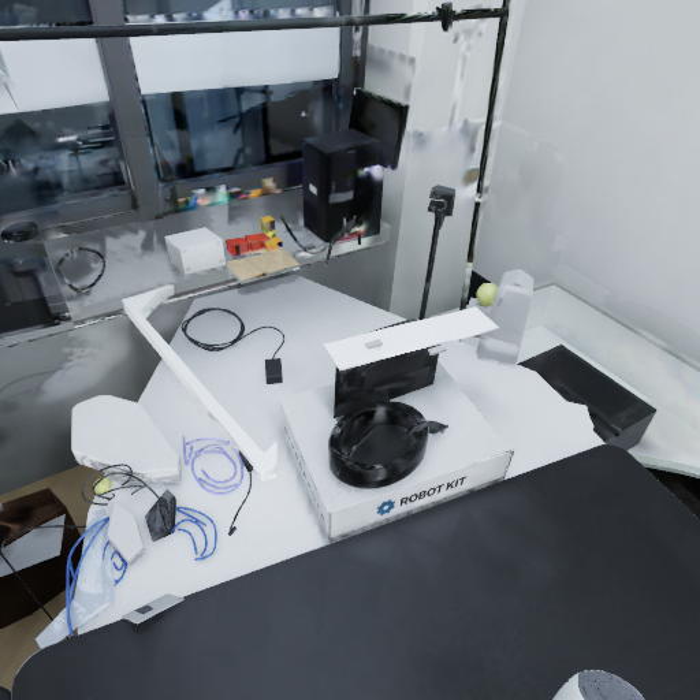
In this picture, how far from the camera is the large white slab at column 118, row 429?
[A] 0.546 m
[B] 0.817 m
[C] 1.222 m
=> [C] 1.222 m
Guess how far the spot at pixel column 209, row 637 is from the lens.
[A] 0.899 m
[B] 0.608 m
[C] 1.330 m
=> [A] 0.899 m
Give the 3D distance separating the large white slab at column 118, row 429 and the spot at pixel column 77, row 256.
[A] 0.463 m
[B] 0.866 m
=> [B] 0.866 m
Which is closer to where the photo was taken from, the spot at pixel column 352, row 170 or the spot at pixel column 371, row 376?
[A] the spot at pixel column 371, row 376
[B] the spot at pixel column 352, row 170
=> [A] the spot at pixel column 371, row 376
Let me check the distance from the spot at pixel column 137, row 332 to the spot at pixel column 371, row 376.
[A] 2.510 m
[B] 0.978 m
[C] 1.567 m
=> [B] 0.978 m
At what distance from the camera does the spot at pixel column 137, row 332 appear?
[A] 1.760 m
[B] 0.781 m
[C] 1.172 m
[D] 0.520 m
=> [A] 1.760 m
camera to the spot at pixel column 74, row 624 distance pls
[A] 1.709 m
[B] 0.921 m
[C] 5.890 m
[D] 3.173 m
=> [B] 0.921 m
